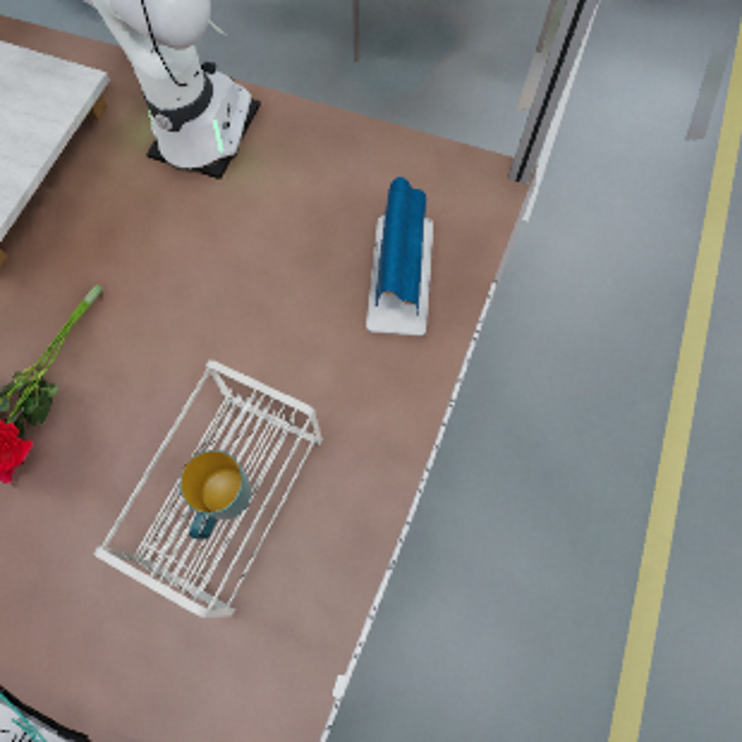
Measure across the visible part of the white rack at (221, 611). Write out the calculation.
True size ≈ 30.5 cm
Opposite edges: (158, 592), (275, 390)
Size in pixels = √((275 − 158)² + (592 − 390)²) = 233 px
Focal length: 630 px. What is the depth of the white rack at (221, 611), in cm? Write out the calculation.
Distance = focal length × true size ÷ size in pixels = 630 × 30.5 ÷ 233 = 82.5 cm
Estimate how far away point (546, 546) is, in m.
1.637
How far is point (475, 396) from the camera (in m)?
1.795
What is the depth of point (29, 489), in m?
1.052
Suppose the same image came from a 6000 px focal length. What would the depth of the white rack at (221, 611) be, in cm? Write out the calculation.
Distance = focal length × true size ÷ size in pixels = 6000 × 30.5 ÷ 233 = 785.4 cm
